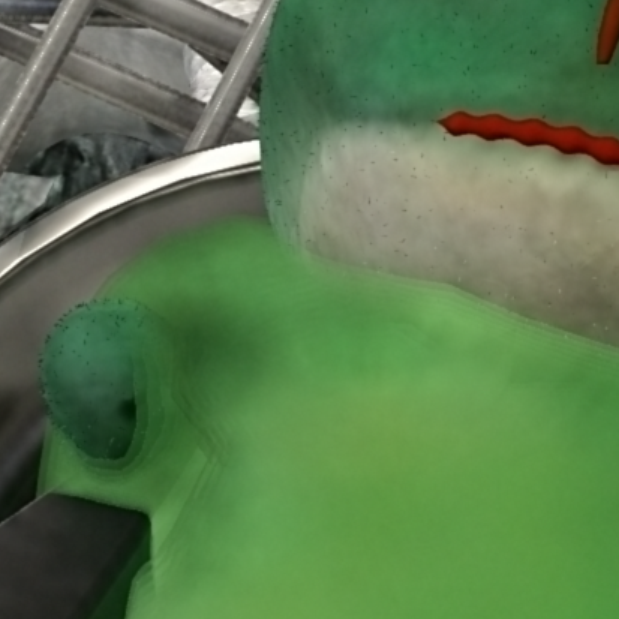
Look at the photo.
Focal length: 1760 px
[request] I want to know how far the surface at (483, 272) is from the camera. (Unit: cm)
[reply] 8.9
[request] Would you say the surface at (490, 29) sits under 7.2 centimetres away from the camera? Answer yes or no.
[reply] no
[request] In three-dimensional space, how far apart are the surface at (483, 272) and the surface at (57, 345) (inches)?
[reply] 0.9
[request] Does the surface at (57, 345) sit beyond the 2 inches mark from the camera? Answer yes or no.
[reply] yes
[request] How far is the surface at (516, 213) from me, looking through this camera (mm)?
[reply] 88
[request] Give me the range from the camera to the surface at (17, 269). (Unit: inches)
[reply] 6.1
